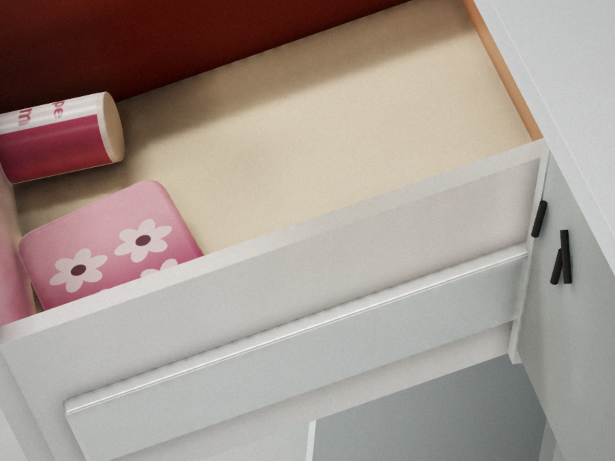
Q1. For pixel [414, 168] and pixel [450, 286], whose distance to the camera is larger?
A1. That's pixel [414, 168].

Q2. Could you tell me how far apart pixel [318, 71] and pixel [450, 286] really are?
A2. roughly 26.9 cm

Q3. How far off is pixel [233, 440] from whoever took this picture?
A3. 102.5 cm or so.

Q4. Need the closer of pixel [447, 236] and pixel [98, 86] to the camera.
A4. That's pixel [447, 236].

Q5. Distance of pixel [536, 260] from the lens?
A5. Pixel [536, 260] sits about 96.8 cm away.

